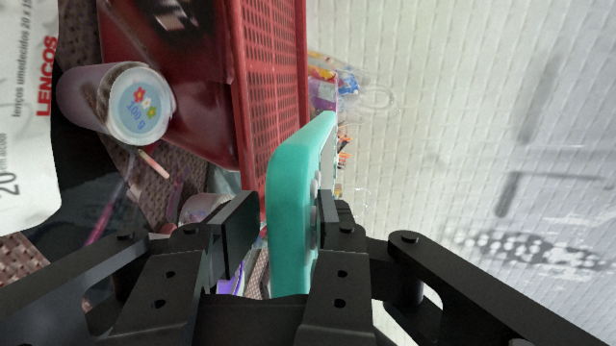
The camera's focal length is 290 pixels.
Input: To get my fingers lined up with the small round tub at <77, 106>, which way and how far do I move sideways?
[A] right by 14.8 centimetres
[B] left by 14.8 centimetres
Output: [B] left by 14.8 centimetres
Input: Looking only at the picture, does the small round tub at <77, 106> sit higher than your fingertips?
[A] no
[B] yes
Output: [B] yes
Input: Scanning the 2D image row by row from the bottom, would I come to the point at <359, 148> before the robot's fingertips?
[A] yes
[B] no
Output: [B] no
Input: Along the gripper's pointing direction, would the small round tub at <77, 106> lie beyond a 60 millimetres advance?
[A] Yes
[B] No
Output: [A] Yes
